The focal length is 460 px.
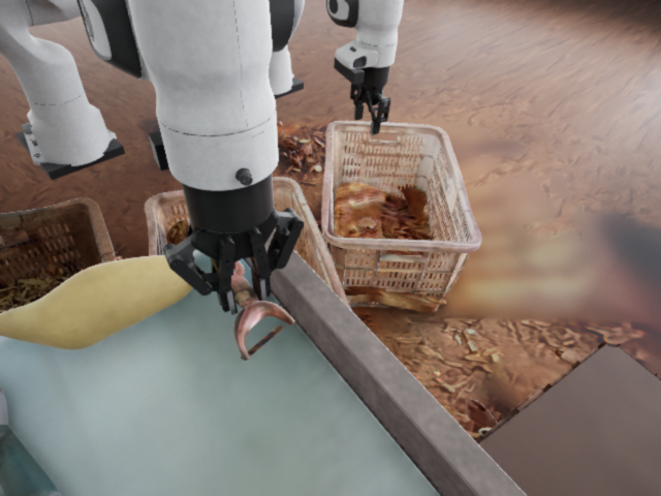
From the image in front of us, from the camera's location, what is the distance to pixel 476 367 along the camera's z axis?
1.121 m

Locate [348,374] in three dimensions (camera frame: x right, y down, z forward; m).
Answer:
(0.020, 0.141, 0.510)

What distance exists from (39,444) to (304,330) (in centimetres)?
29.4

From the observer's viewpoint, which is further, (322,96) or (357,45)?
(322,96)

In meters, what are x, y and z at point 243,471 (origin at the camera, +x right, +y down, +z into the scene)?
(-0.085, 0.217, 0.445)

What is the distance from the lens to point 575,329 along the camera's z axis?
1.223 metres

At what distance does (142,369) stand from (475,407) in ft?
2.526

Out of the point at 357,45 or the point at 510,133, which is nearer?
the point at 357,45

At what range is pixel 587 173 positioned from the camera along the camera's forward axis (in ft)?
5.786

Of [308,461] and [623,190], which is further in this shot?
[623,190]

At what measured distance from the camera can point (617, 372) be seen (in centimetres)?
81.8

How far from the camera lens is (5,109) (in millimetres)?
1844

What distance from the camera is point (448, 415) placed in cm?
43.4

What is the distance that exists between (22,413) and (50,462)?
0.067 meters

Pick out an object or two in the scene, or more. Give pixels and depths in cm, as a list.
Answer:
- peel crate (85,219): 108.1 cm
- white crate (449,199): 126.4 cm
- peeled root (129,284): 50.2 cm
- peeler (246,315): 46.2 cm

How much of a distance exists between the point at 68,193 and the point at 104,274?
1185mm

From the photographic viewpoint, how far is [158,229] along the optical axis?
1.039 m

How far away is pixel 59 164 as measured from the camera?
3.352 ft
